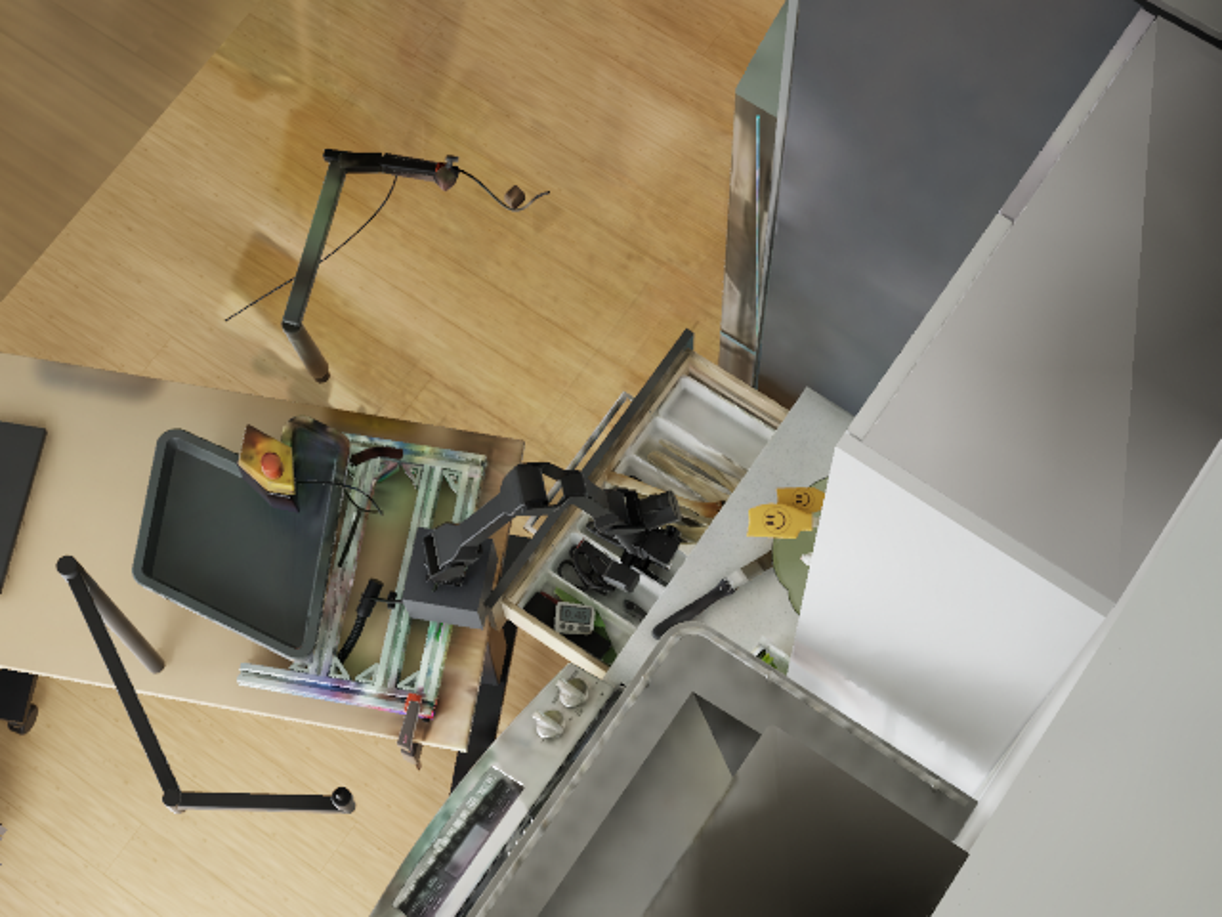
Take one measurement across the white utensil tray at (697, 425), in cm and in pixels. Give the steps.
Physical size ≈ 19.3 cm
Edge pixels: (649, 419), (731, 477)
Apparent size = √((731 - 649)² + (477 - 419)²) = 100 px
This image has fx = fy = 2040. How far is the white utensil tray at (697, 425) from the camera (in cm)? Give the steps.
Distance = focal length × physical size / apparent size = 2040 × 19.3 / 100 = 393.7 cm
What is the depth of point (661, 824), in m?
2.580
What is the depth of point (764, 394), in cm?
397.1
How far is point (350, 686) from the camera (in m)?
3.759
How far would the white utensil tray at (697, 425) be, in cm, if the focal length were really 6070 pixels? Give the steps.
Distance = focal length × physical size / apparent size = 6070 × 19.3 / 100 = 1171.5 cm
